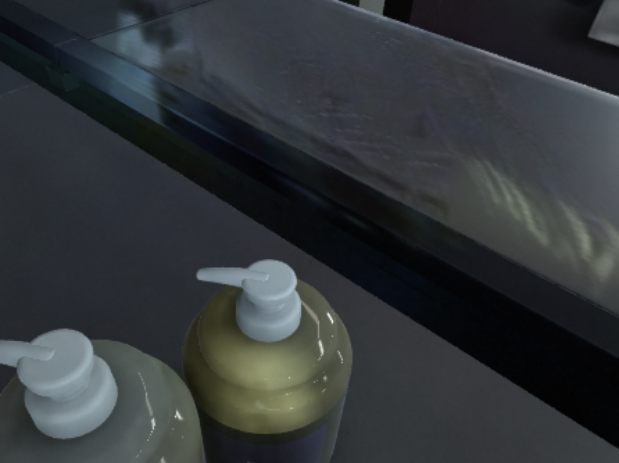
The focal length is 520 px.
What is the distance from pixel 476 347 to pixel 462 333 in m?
0.015

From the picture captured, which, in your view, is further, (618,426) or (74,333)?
(618,426)

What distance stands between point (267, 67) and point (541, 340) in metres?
0.427

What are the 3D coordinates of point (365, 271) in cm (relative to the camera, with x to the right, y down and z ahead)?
(4.7, 3.4, 44.5)

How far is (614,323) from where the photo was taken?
1.172 ft

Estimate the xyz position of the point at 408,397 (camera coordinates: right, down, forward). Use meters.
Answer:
(0.065, 0.109, 0.342)

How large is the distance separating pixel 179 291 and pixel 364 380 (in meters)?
0.153

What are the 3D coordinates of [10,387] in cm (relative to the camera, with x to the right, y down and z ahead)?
(-11.2, 5.9, 19.2)

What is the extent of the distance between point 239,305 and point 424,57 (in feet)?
1.757

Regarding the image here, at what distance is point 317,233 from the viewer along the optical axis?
1.561 feet

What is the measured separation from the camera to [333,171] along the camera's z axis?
466 millimetres

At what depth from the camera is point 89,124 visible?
0.560 m

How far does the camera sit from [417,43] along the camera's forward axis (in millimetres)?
699

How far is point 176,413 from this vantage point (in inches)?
8.03

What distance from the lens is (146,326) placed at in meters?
0.370

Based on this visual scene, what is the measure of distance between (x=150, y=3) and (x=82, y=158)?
341 mm

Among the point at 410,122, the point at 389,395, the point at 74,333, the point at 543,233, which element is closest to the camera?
the point at 74,333

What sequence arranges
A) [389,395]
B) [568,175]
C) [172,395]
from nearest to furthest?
[172,395]
[389,395]
[568,175]

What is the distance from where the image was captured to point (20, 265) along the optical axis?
0.405m

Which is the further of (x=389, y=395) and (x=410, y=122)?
(x=410, y=122)

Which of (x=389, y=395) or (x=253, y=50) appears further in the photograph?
(x=253, y=50)

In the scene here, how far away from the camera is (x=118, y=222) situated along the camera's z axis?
1.472 feet

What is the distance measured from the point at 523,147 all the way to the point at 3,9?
0.663m
